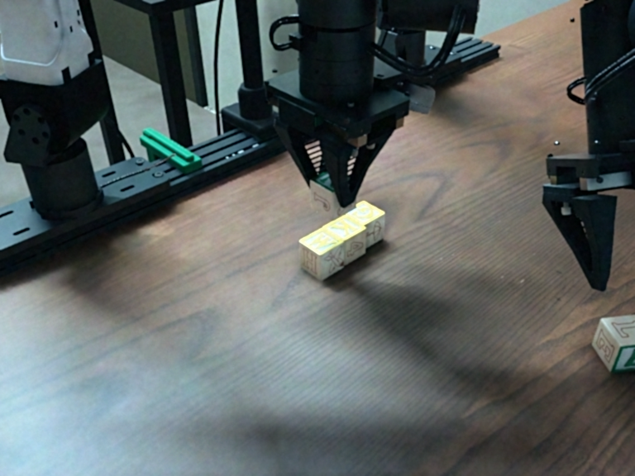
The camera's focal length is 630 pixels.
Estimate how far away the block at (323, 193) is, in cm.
53.8
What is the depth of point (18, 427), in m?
0.451
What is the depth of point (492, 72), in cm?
96.1
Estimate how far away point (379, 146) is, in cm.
51.1
